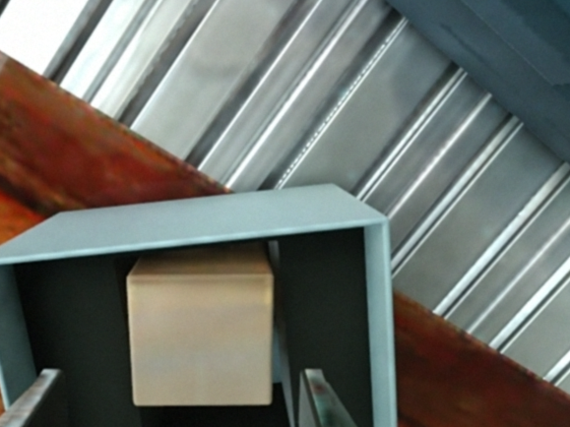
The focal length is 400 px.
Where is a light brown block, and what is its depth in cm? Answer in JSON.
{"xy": [194, 359], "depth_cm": 15.7}
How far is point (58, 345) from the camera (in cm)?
16.4
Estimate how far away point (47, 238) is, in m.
0.156
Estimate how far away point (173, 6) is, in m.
0.193
